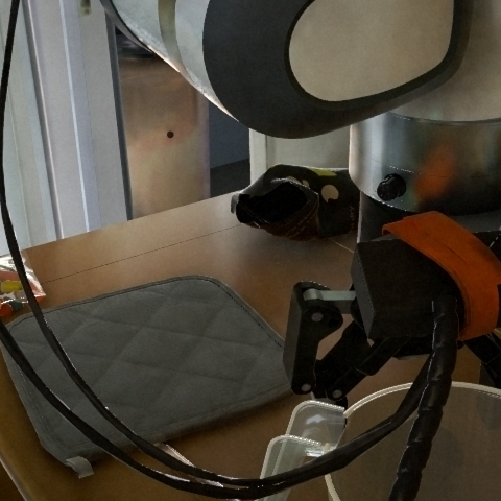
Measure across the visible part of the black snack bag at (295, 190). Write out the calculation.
Actual span ≈ 7.4 cm
Opposite edges: (292, 239), (298, 164)
Span in pixels = sqrt((298 - 292)^2 + (239 - 164)^2) = 75 px
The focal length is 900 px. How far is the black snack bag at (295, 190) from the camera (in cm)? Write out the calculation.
Depth = focal length * actual span / span in pixels = 900 * 7.4 / 75 = 88.8 cm
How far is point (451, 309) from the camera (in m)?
0.36
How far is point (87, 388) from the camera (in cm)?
36.9
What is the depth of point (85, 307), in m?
0.78
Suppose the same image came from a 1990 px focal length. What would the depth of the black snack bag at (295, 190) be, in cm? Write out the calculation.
Depth = focal length * actual span / span in pixels = 1990 * 7.4 / 75 = 196.3 cm
